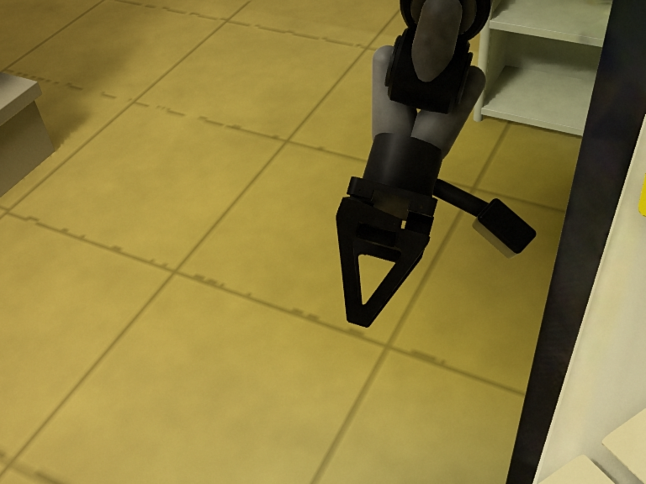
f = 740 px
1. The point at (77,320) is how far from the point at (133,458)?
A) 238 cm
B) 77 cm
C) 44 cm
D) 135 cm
C
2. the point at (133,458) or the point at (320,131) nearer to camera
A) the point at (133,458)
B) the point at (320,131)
A
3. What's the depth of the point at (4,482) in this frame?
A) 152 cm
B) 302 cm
A
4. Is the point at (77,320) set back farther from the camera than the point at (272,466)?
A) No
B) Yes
B
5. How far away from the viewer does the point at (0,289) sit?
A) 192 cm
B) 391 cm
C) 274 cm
A
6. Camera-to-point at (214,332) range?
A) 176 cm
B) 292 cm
A
